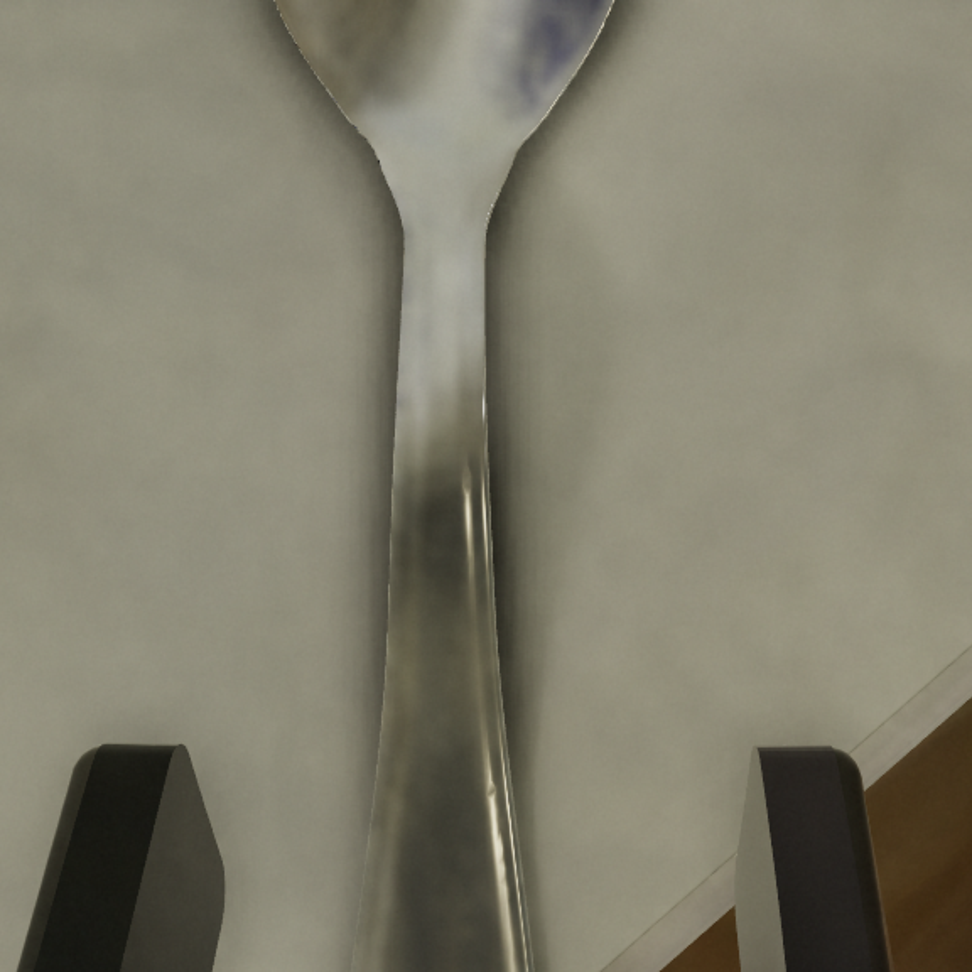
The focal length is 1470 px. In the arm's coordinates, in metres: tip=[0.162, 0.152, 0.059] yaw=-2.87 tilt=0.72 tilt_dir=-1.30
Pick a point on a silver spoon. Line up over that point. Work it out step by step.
Silver spoon: at (468, 896)
Spot straight below the gripper: (498, 699)
Error right in the image ≈ -0.003 m
Error up in the image ≈ -0.021 m
Image right, in the arm's axes = (cos(yaw), sin(yaw)) = (cos(-2.87), sin(-2.87)) = (-0.963, -0.268)
Image up, in the arm's axes = (-sin(yaw), cos(yaw)) = (0.268, -0.963)
Move = error right × image right + error up × image up = -0.003 × (-0.963, -0.268) + (-0.021) × (0.268, -0.963) = (-0.003, 0.021) m
Target = tip + move = (0.162, 0.152) + (-0.003, 0.021) = (0.159, 0.173) m
Distance to move = √((-0.003)² + 0.021²) = 0.021 m
Lined up before moving (within 0.02 m)? 0.021 ≥ 0.02, so no
